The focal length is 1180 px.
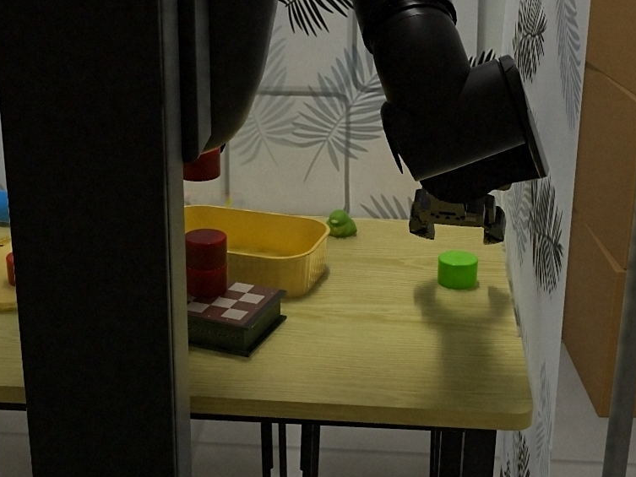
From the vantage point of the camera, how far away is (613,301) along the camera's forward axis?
8.672 ft

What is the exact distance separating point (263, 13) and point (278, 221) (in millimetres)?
548

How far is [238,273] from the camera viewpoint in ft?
5.117

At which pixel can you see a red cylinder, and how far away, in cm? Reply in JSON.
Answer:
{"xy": [212, 279], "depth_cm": 145.3}

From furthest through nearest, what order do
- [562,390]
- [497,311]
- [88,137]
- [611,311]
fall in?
[562,390]
[611,311]
[497,311]
[88,137]

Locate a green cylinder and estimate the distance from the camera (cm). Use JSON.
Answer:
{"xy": [451, 270], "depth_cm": 158.6}

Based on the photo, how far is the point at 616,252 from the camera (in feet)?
8.722

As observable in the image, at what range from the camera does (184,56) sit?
107.1 centimetres

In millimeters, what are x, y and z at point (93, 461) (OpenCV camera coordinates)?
(-220, 218, 1150)

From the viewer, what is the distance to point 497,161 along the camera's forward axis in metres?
1.086

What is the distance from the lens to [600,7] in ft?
9.005

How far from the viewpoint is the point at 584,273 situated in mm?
2900

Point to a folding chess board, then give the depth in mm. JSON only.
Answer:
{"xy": [216, 324], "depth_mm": 1400}

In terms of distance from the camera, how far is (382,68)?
3.300ft

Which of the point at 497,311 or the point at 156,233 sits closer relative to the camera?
the point at 156,233

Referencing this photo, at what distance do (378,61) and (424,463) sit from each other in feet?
5.531

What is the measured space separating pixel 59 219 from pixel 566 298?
7.277ft

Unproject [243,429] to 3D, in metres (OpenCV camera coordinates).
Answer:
(-0.170, 0.436, 2.685)

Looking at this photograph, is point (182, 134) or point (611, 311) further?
point (611, 311)

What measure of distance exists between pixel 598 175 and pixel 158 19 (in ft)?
6.437
